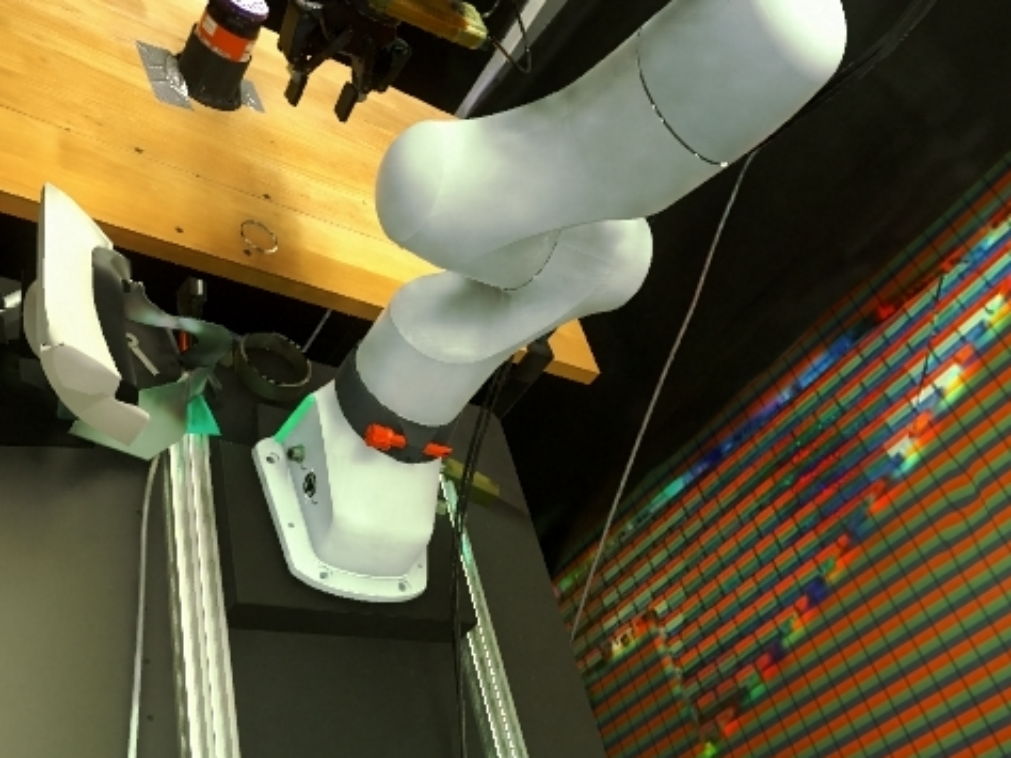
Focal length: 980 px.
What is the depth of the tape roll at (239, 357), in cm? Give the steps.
Real span ~ 8.5 cm
Edges: (241, 340), (302, 390)
Apparent span = sqrt((302 - 241)**2 + (390 - 340)**2) = 79 px
Distance from the camera = focal length * real span / apparent span = 980 * 8.5 / 79 = 105.4 cm
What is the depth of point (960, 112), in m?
1.296
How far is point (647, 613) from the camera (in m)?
1.705
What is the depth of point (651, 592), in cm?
170.7
